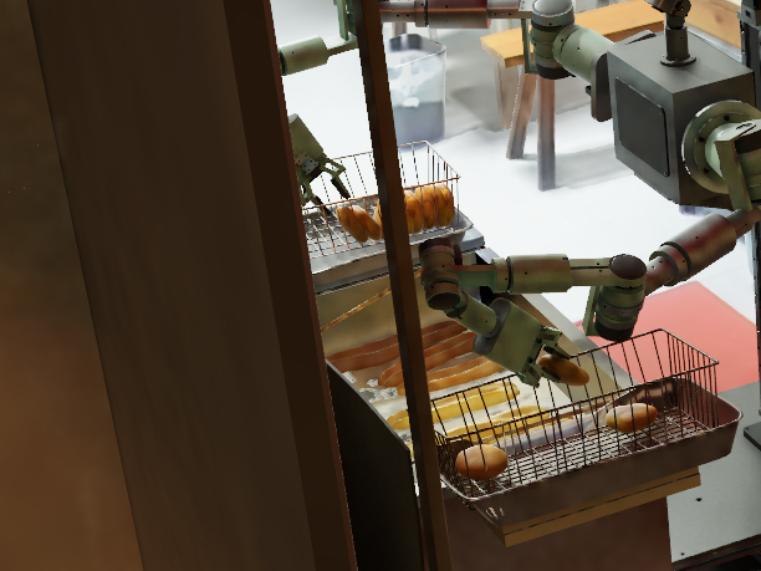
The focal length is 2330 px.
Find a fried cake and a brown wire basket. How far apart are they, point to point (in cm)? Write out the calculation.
Fried cake: pixel (551, 362), depth: about 388.7 cm
Brown wire basket: pixel (715, 362), depth: about 386.6 cm
Offset across the image: about 27.0 cm
Depth offset = 388.7 - 386.6 = 2.1 cm
Straight-line distance = sqrt(offset across the image^2 + depth offset^2) = sqrt(27.0^2 + 2.1^2) = 27.1 cm
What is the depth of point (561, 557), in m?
4.154
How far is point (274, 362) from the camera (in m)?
3.395
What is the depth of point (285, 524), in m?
3.632
